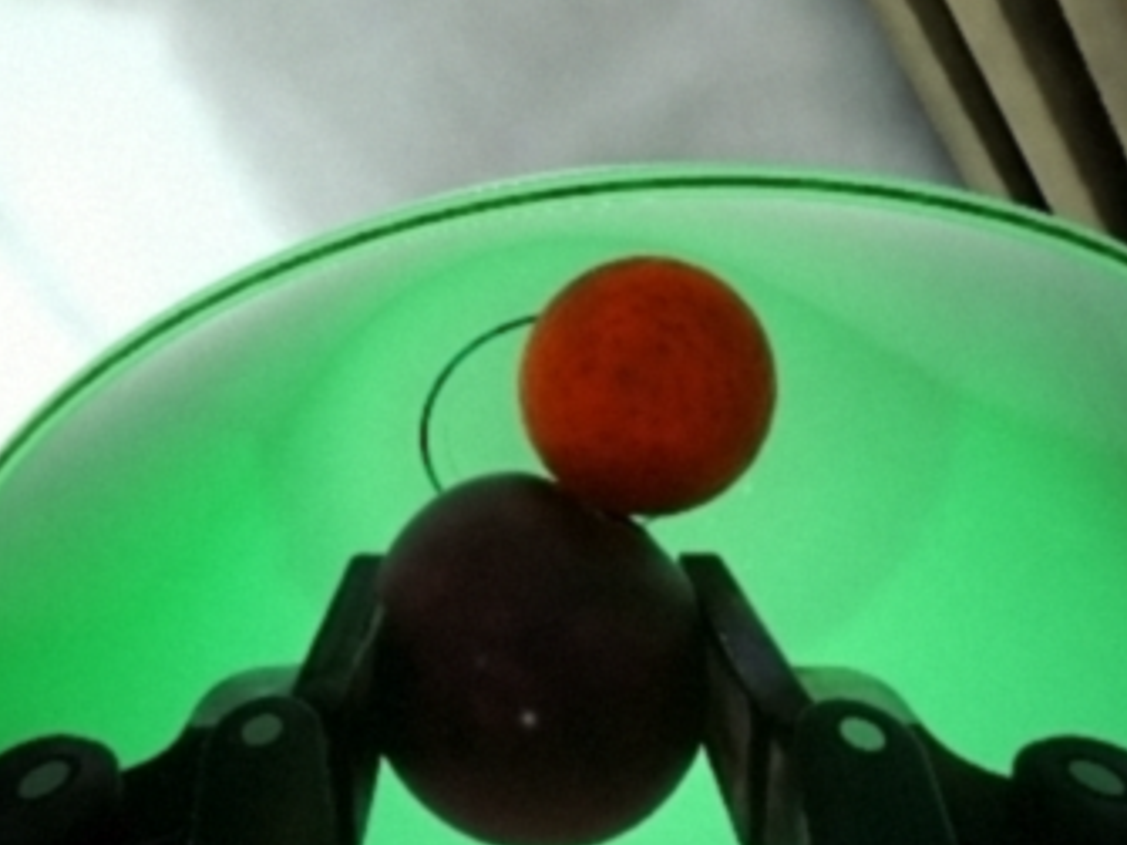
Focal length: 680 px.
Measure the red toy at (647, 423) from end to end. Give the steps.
Actual size ≈ 4.1 cm
Opposite edges: (647, 255), (647, 517)
Apparent size = 517 − 255 = 262 px
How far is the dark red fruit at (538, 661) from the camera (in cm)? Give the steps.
Actual size ≈ 4.3 cm
Opposite edges: (383, 669), (705, 654)
Apparent size = √((705 − 383)² + (669 − 654)²) = 322 px
Depth = focal length × actual size ÷ apparent size = 680 × 4.3 ÷ 322 = 9.1 cm
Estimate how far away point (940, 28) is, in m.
0.104
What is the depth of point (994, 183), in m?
0.117
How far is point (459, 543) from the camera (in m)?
0.093
